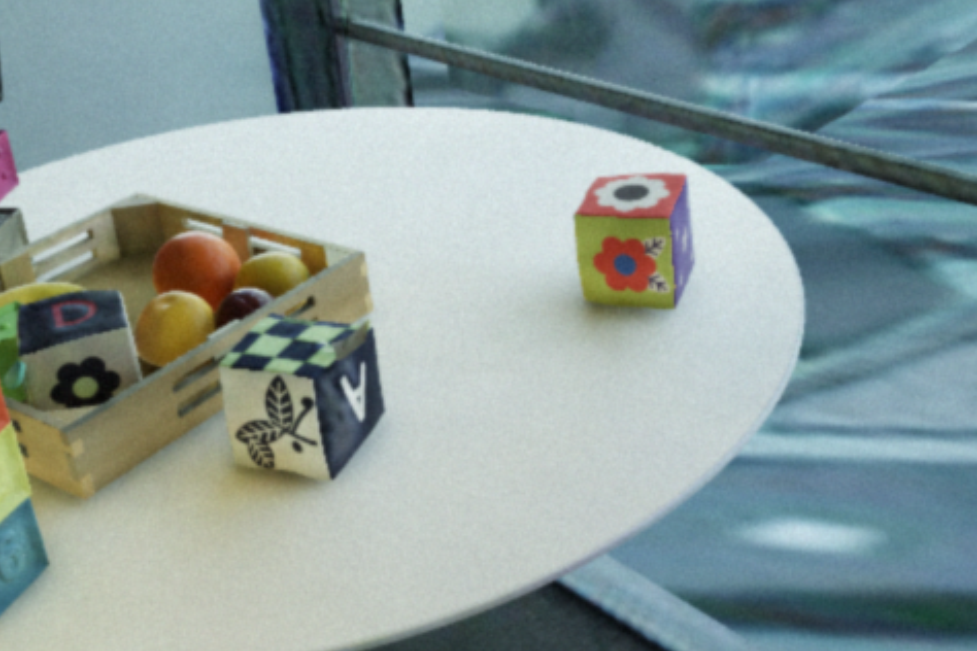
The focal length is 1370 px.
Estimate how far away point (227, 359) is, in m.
0.913
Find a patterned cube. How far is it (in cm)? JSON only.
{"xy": [299, 425], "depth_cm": 89.7}
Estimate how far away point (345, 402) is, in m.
0.914
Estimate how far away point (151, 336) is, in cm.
103.3
